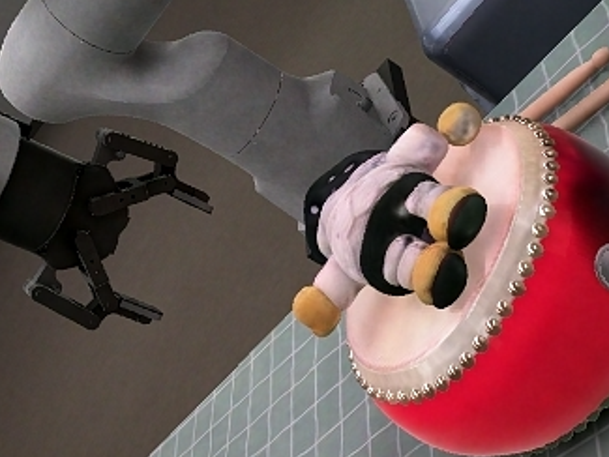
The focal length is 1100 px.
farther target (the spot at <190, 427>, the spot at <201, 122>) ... The spot at <190, 427>
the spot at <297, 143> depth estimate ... 113 cm
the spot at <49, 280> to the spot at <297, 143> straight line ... 38 cm
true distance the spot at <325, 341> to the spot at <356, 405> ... 13 cm
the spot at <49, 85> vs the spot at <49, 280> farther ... The spot at <49, 85>
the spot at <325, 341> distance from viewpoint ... 112 cm
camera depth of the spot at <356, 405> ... 100 cm
